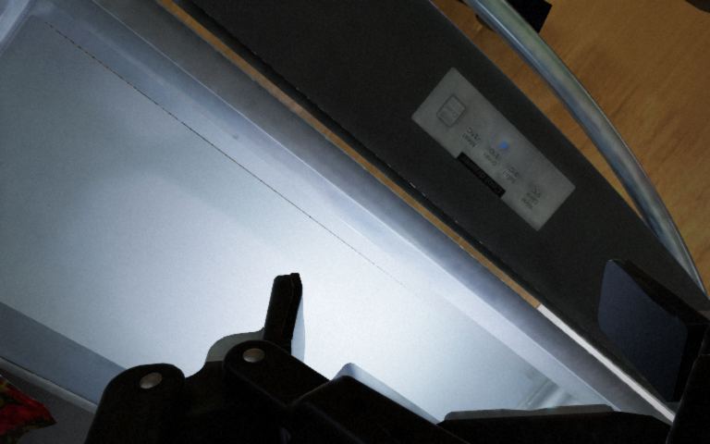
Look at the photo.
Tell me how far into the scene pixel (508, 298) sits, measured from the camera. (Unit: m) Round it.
0.50 m, roughly.

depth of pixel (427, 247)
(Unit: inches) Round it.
Estimated at 18 in.

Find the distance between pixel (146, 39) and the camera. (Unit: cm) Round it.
38 cm or so.

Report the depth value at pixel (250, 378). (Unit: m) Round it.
Around 0.10 m.

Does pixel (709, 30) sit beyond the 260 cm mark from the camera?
No

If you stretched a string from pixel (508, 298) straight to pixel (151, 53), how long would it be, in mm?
~359 mm

